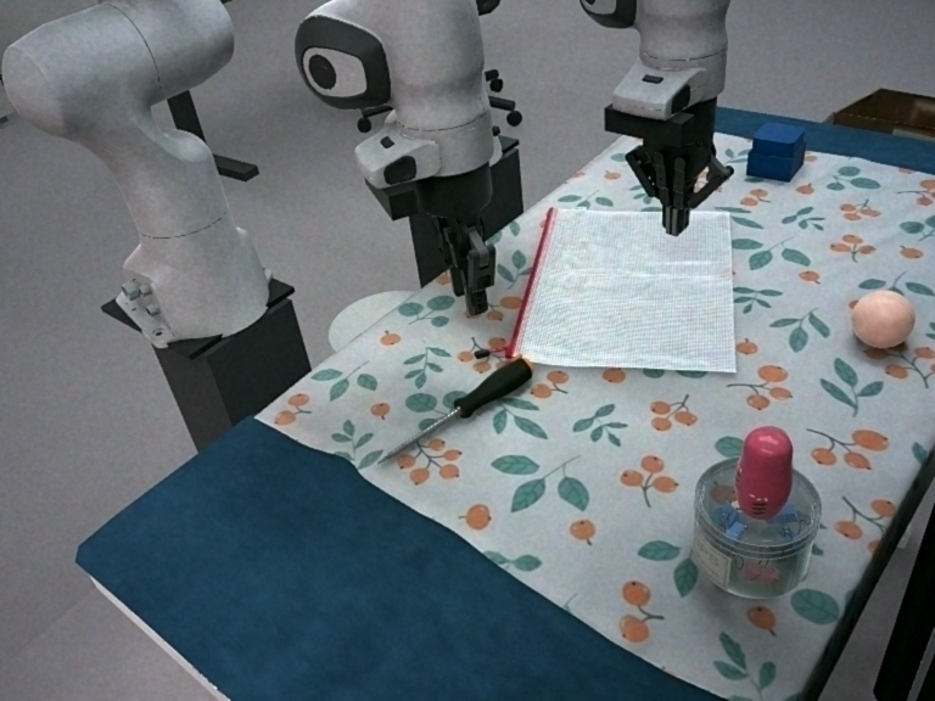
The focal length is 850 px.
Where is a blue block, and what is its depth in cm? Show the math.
Pixel: (771, 139)
Opposite edges: (772, 179), (781, 124)
Size in pixels = √((781 - 772)² + (179 - 124)²) = 56 px
Real size ≈ 8.2 cm
Depth = focal length · real size / size in pixels = 850 · 8.2 / 56 = 124.5 cm
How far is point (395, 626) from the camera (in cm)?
71.0
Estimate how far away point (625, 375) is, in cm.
92.5
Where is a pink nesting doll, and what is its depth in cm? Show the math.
Pixel: (766, 488)
Opposite edges: (735, 472), (792, 474)
Size in pixels = √((792 - 735)² + (474 - 472)²) = 57 px
Real size ≈ 4.1 cm
Depth = focal length · real size / size in pixels = 850 · 4.1 / 57 = 61.1 cm
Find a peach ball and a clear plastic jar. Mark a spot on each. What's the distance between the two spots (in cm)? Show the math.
Peach ball: pixel (888, 315), depth ≈ 87.7 cm
Clear plastic jar: pixel (784, 570), depth ≈ 66.6 cm
Offset in the image plane ≈ 27.7 cm
Depth offset = 87.7 - 66.6 = 21.1 cm
Straight-line distance = √(offset in the image plane² + depth offset²) = √(27.7² + 21.1²) = 34.8 cm
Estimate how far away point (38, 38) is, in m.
0.831
